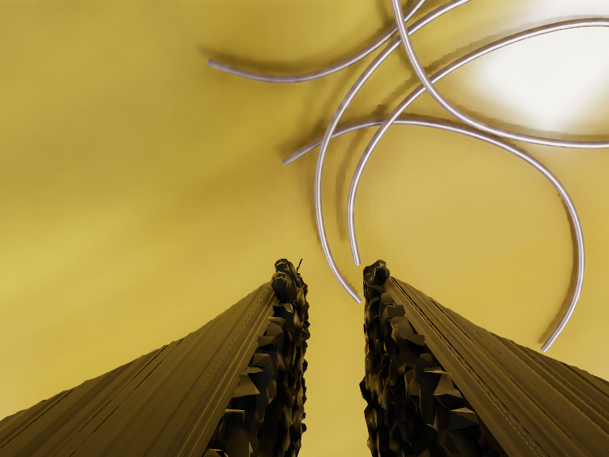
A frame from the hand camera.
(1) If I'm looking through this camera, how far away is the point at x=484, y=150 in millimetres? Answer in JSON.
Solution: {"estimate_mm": 123}
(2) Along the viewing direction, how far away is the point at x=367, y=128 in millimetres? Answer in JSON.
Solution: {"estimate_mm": 122}
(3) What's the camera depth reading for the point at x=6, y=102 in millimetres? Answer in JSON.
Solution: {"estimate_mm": 122}
